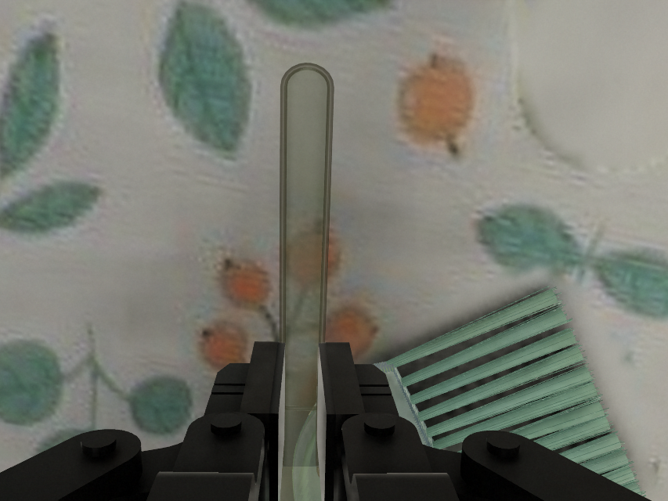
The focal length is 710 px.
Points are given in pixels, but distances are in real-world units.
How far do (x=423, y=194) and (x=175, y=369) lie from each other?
10.0 cm

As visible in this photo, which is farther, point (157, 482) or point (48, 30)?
point (48, 30)

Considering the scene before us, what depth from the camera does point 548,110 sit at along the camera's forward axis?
0.725 ft

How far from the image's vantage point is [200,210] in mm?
224

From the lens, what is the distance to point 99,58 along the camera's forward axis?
212mm

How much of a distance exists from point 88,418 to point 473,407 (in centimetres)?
13.1

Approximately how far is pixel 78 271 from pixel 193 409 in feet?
0.20

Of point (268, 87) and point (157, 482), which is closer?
point (157, 482)

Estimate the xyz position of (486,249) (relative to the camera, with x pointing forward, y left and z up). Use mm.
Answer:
(231, -49, 0)

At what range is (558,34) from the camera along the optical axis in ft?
0.71

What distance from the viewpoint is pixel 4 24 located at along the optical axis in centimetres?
20.9

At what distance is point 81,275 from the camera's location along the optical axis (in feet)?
0.75

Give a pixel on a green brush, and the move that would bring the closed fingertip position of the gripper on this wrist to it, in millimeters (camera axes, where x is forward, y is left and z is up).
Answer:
(587, 425), offset (89, -92, -28)

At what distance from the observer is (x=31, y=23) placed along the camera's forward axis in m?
0.21

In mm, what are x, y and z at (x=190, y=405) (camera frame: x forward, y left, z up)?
(239, 48, -53)

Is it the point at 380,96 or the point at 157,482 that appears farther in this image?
the point at 380,96

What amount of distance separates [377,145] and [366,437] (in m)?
0.13

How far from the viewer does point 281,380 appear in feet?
0.43
